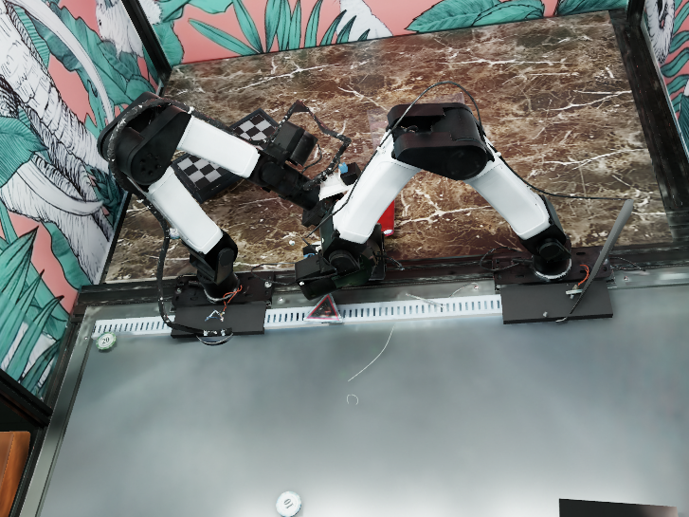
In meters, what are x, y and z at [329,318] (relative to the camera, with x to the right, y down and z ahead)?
(-0.027, 0.108, 1.216)

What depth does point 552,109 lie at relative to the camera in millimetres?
1449

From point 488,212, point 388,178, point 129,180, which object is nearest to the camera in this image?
point 388,178

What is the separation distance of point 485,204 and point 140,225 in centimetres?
73.3

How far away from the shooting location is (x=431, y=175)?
4.580ft

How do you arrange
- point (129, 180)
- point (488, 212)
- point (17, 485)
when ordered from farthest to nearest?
point (488, 212), point (17, 485), point (129, 180)

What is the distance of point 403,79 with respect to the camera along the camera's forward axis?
160.2 cm

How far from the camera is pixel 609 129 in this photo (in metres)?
1.382

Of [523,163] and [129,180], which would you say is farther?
[523,163]

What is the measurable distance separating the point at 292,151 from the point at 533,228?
0.455 metres

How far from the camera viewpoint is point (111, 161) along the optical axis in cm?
98.1

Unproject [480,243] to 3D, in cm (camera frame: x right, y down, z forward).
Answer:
(25.7, -2.9, 126.6)

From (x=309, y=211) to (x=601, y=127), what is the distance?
0.628 metres

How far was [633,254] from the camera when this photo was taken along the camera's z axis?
1.188 meters

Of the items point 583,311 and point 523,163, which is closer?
point 583,311

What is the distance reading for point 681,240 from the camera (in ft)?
3.980

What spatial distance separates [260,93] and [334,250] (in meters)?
0.763

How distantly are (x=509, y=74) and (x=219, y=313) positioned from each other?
33.39 inches

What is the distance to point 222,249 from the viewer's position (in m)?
1.193

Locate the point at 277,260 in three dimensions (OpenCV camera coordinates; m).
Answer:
(-0.133, 0.004, 1.334)

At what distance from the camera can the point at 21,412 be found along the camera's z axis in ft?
3.788

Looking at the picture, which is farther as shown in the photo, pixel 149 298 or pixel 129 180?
pixel 149 298

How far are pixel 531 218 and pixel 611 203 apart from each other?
307mm
